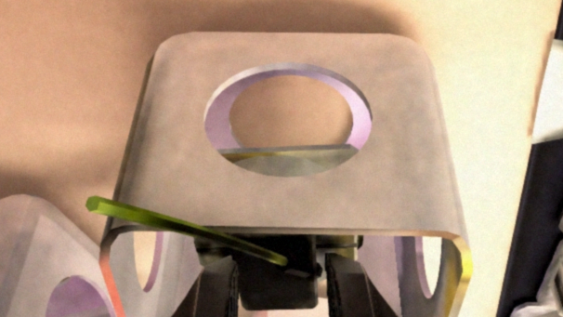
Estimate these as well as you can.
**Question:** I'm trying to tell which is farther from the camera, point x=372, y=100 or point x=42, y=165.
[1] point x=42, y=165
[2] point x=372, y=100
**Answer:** [1]

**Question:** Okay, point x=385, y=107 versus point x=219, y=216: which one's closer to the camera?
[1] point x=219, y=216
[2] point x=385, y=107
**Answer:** [1]

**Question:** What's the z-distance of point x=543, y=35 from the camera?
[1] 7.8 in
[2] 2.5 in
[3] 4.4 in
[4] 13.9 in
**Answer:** [1]

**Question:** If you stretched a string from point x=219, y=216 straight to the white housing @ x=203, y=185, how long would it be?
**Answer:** 0.4 in.

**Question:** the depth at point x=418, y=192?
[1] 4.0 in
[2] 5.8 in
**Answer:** [2]

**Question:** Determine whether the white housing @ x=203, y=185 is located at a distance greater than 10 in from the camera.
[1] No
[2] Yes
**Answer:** [1]

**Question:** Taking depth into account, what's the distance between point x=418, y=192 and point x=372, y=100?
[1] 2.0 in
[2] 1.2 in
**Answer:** [2]

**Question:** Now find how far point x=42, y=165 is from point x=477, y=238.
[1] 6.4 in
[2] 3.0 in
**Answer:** [1]

